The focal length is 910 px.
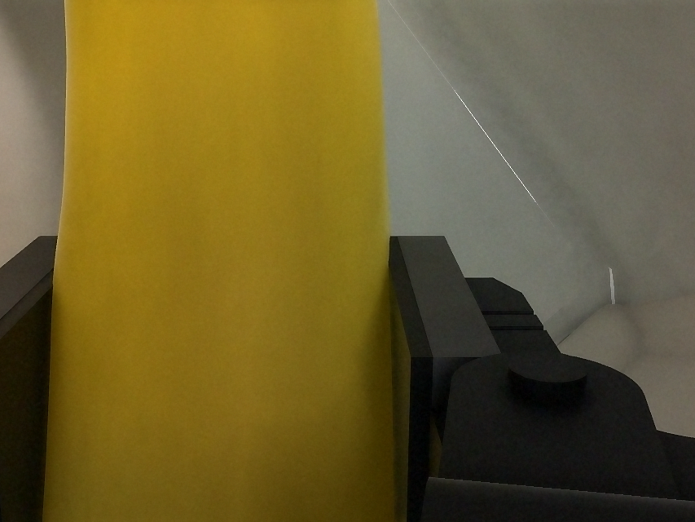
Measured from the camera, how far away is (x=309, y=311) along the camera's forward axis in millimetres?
74

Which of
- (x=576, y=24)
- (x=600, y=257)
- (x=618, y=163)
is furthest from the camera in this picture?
(x=600, y=257)

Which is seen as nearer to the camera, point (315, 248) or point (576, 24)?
point (315, 248)

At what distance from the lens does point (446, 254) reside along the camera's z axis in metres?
0.090

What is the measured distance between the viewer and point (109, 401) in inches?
2.80

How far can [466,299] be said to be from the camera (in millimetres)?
77

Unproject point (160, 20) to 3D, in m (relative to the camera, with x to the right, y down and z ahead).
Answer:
(-0.016, -0.021, 0.079)

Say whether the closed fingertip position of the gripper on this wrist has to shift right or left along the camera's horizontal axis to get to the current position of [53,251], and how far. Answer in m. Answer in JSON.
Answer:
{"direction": "left", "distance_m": 0.018}

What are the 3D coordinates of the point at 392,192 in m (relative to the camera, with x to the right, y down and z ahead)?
(0.012, -0.018, 0.241)

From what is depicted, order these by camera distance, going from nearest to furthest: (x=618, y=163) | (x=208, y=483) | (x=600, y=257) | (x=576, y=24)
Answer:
1. (x=208, y=483)
2. (x=576, y=24)
3. (x=618, y=163)
4. (x=600, y=257)

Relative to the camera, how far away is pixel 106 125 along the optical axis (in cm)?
7.8

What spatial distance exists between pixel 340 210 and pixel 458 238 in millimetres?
167

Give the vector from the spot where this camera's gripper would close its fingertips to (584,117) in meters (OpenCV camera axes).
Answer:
(0.068, -0.043, 0.121)

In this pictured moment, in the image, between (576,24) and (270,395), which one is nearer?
(270,395)

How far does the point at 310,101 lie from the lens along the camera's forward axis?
81mm

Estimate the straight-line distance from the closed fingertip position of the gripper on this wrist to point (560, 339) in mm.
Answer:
182

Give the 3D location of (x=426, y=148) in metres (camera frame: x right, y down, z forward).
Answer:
(0.021, -0.030, 0.243)

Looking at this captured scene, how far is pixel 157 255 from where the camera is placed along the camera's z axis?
0.074 metres

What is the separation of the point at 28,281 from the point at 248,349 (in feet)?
0.078

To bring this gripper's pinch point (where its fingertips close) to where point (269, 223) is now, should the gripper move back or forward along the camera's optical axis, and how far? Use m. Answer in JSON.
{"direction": "back", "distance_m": 0.022}

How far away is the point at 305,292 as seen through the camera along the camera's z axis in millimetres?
75

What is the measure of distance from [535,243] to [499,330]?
0.172 meters

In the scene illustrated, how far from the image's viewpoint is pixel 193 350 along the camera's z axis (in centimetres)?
7.1

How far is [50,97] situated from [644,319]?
0.550ft

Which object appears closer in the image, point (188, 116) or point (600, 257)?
point (188, 116)

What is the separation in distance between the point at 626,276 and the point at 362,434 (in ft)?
0.623
